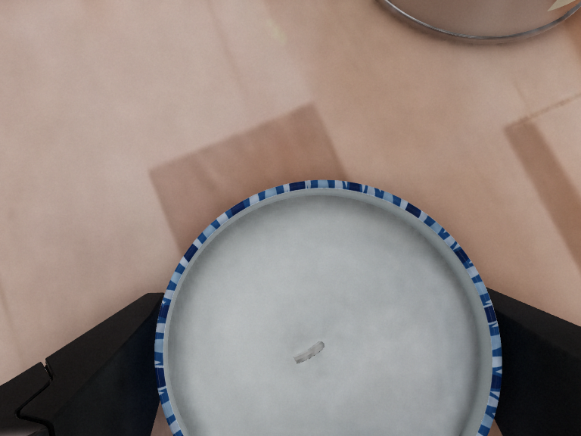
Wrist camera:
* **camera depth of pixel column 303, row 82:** 13.9 centimeters
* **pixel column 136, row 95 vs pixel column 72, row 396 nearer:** Pixel column 72, row 396
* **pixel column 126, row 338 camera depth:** 8.5 centimeters
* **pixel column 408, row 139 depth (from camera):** 13.7 centimeters
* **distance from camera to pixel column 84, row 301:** 12.4 centimeters
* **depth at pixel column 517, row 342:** 9.2 centimeters
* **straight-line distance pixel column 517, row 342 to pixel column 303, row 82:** 8.2 centimeters
